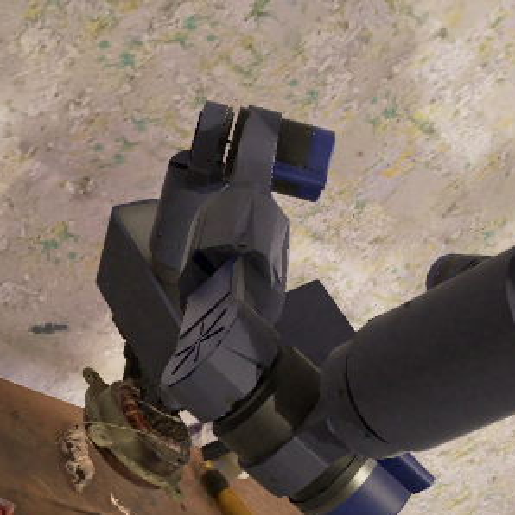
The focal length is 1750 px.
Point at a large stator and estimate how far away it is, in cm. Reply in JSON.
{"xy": [142, 457], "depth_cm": 142.0}
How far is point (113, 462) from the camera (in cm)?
142.6
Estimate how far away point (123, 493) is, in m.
1.81
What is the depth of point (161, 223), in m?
1.32
